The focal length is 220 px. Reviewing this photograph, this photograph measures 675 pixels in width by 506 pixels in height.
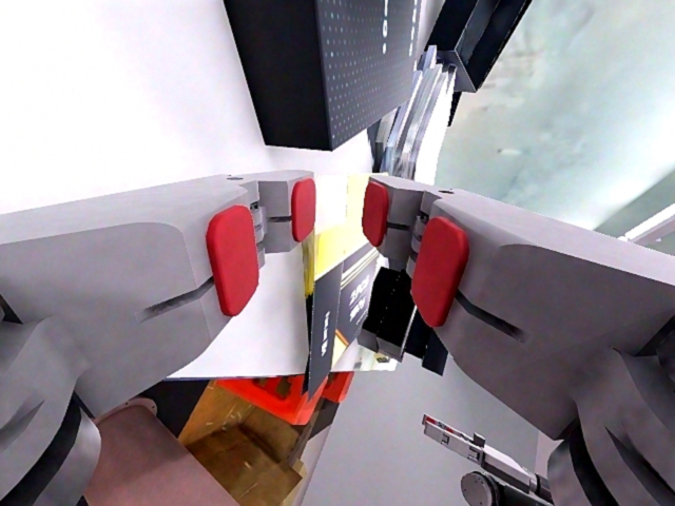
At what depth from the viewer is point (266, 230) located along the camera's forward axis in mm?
101

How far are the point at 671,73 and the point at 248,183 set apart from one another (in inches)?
39.85

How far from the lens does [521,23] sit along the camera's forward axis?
0.549 meters

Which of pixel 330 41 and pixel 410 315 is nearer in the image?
pixel 330 41

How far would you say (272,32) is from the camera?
0.104 meters

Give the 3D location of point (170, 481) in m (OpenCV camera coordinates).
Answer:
(-0.346, 0.473, 0.456)

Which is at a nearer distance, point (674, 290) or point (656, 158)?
point (674, 290)

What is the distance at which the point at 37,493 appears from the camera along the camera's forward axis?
29 mm

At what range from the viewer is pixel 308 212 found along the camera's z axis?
120 millimetres

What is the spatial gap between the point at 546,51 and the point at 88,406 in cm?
96.5

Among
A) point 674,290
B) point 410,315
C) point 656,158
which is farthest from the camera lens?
point 656,158

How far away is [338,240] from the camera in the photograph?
0.682 ft

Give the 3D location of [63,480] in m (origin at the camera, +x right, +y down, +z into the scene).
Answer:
(-0.039, 0.033, 0.032)

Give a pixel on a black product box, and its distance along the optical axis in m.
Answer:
[391,341], 0.437 m

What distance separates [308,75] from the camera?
10.8cm

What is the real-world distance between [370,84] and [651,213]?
4.259 ft

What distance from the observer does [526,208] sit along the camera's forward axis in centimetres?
100.2

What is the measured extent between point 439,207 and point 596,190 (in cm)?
120.7
